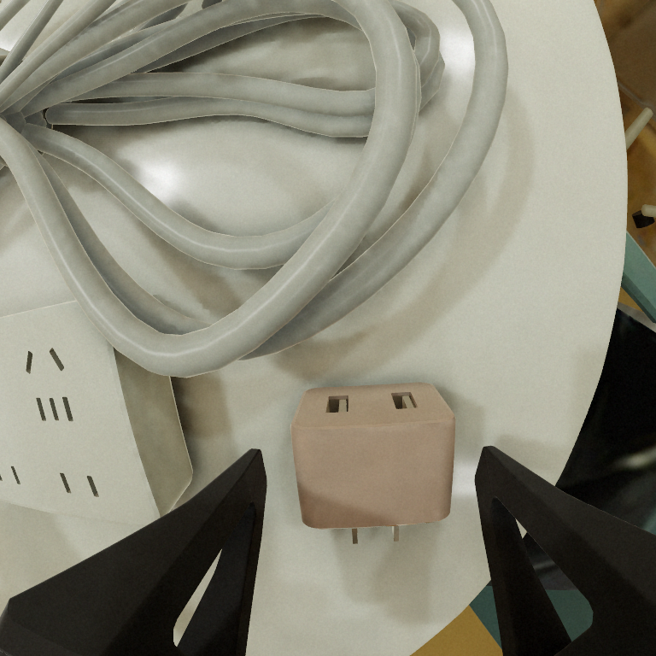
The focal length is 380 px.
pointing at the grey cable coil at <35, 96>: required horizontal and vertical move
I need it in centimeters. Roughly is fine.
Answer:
11 left; 11 up
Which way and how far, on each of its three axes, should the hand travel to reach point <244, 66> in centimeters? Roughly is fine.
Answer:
4 left; 11 up; 5 forward
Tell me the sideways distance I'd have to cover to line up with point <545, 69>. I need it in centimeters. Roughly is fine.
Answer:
6 right
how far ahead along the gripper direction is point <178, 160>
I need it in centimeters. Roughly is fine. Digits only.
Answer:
4
